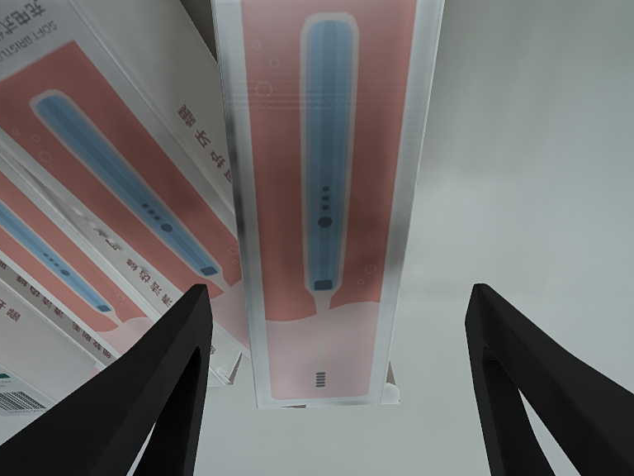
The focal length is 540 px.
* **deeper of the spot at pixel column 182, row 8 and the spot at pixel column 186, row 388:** the spot at pixel column 182, row 8
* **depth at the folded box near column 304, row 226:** 0.145 m
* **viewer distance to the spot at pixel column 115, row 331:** 0.244 m
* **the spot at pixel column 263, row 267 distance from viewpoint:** 0.154 m
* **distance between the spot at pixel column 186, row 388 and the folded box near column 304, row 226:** 0.052 m
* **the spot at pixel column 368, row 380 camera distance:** 0.194 m
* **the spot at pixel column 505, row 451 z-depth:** 0.112 m
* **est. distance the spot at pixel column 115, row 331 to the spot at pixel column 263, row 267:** 0.123 m
